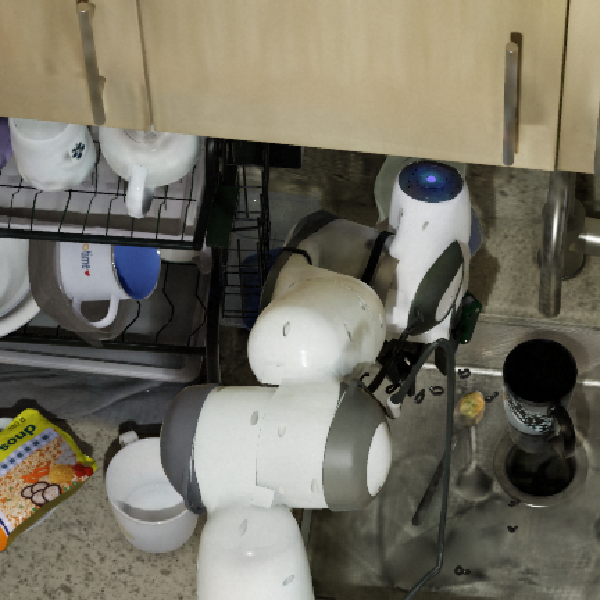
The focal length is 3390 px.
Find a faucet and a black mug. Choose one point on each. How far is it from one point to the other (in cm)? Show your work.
Faucet: at (553, 274), depth ~ 364.7 cm
Black mug: at (534, 392), depth ~ 402.0 cm
Gap in the image plane ~ 13.9 cm
Depth gap = 402.0 - 364.7 = 37.3 cm
Straight-line distance = sqrt(gap in the image plane**2 + depth gap**2) = sqrt(13.9**2 + 37.3**2) = 39.8 cm
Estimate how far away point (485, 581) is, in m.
3.958
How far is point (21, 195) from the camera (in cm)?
371.6
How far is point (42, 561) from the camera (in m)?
3.779
